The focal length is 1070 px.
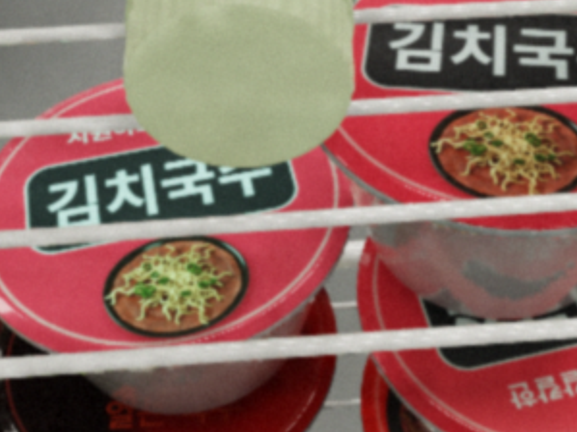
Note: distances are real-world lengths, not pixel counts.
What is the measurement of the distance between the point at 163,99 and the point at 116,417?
0.248 meters

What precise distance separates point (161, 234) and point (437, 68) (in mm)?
136

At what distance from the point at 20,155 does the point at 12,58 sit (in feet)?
2.711

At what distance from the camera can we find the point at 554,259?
10.66 inches

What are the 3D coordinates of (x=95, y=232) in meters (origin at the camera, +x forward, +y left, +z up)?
(0.168, 0.030, -0.002)

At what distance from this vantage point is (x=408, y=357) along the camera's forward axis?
0.303 meters

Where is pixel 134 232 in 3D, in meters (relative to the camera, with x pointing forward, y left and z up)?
(0.168, 0.024, -0.002)

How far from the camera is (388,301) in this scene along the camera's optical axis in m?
0.316

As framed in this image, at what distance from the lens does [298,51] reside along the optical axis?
0.138 metres

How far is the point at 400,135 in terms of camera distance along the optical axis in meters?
0.268

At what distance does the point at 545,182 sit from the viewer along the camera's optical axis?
255mm

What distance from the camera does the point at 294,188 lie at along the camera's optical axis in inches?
13.66

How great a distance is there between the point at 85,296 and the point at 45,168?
2.21 inches

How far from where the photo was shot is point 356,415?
854 millimetres

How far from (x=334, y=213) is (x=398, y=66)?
12.6 cm

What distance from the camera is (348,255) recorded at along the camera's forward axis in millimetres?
494

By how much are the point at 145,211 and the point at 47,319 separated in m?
0.047

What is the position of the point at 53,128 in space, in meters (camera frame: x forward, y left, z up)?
(0.184, 0.040, 0.015)
